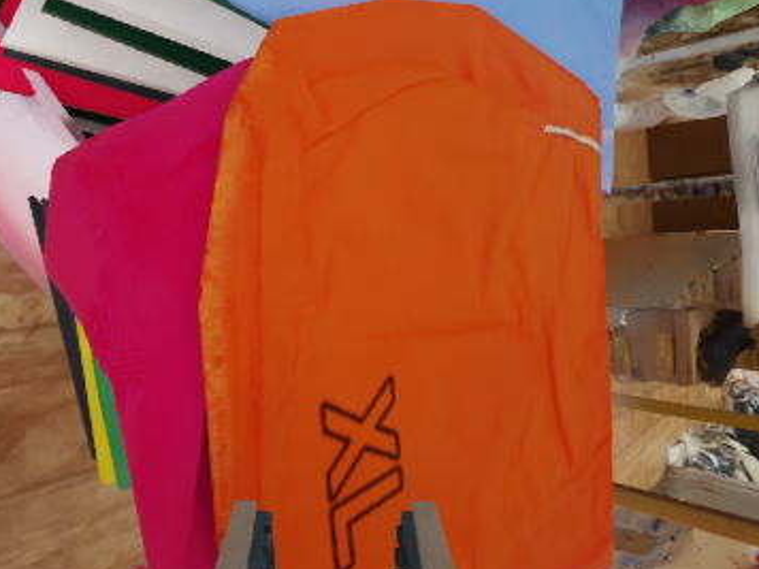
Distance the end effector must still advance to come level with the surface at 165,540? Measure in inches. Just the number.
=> 1.6
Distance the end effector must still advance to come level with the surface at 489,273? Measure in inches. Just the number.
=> 5.9
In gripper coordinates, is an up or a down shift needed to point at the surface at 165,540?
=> down
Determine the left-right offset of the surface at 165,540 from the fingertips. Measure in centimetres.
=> 5.1 to the left
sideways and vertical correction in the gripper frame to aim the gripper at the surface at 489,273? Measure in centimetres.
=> 7.3 to the right, then 2.0 down
